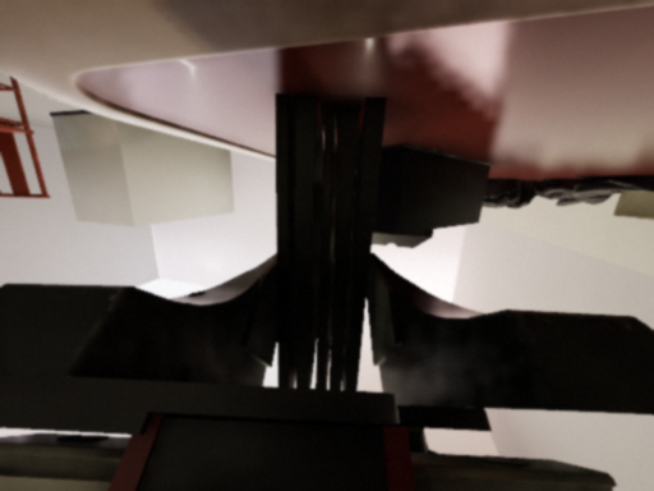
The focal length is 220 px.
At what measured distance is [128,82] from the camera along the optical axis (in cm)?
8.6

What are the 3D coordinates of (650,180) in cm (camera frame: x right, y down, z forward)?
(48.2, -9.6, 33.2)

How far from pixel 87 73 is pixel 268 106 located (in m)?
0.064

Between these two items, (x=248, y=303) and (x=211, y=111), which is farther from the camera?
(x=211, y=111)

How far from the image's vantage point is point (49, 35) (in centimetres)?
5.6

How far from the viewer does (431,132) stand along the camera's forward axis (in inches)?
5.62

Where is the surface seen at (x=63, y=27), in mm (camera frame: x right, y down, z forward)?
(-62, -51, 53)

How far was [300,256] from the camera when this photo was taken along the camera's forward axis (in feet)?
0.354

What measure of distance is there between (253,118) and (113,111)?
6.9 cm

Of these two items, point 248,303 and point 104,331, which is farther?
point 248,303

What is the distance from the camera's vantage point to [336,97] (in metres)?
0.094

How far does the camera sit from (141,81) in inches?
3.34

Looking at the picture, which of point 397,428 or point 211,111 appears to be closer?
point 397,428

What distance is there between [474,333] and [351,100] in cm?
9.7

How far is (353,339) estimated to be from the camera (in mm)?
121

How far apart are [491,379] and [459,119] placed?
0.125 meters

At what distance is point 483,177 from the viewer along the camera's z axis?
0.273 meters
